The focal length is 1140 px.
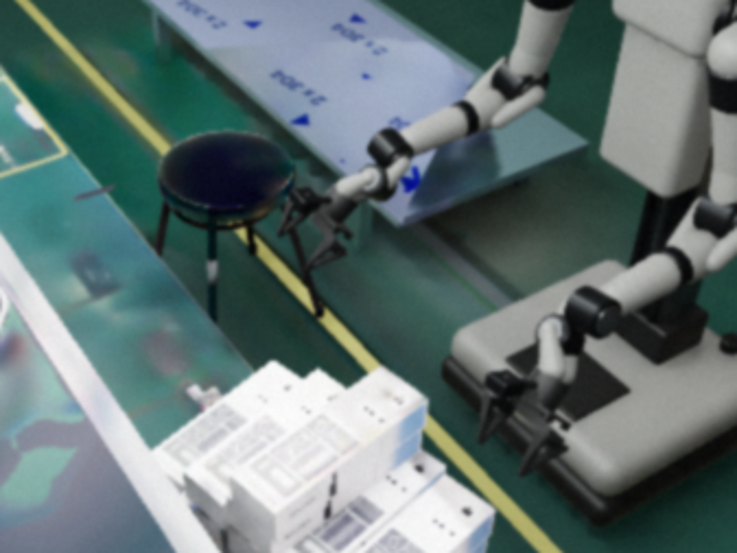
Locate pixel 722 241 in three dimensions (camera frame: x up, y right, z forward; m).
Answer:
(0.053, 0.525, 1.752)

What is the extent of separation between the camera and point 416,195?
8.874 feet

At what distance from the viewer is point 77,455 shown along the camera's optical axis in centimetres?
99.0

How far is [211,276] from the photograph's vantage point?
95.12 inches

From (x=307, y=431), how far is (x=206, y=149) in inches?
56.28

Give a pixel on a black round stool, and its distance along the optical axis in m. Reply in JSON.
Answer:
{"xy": [261, 182], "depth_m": 2.363}

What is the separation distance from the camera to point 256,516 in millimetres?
1067

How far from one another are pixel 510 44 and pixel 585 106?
0.406 m

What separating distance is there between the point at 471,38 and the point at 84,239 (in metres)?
2.238

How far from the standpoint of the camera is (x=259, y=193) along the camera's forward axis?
233.7cm

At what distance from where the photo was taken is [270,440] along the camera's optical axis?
1209 mm

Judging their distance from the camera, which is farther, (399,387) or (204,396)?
(204,396)

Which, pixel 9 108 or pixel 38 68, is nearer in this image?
pixel 9 108

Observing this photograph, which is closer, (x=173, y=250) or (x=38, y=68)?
(x=173, y=250)

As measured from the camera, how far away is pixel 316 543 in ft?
3.650

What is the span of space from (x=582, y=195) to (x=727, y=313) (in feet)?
1.730

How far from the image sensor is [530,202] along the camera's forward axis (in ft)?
10.083

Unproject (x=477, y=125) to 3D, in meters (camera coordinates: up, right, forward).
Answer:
(0.268, 0.192, 2.041)
